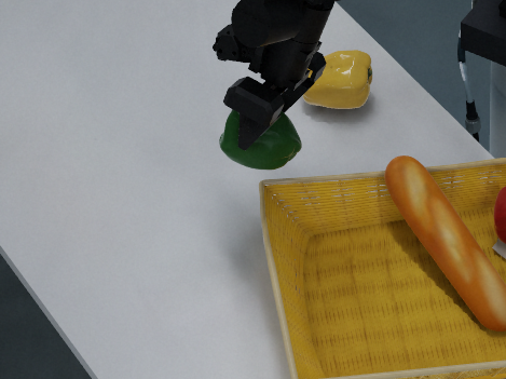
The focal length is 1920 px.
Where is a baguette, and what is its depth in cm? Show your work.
Location: (414, 186)
Endpoints: (432, 256), (470, 231)
Span in the image = √((470 - 432)² + (256 - 231)²) = 45 px
Real span ≈ 5.6 cm
Depth = focal length · real span / span in the image = 1920 · 5.6 / 45 = 238.9 cm
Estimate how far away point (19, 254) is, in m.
2.430
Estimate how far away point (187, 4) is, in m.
2.731
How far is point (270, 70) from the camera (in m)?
2.268
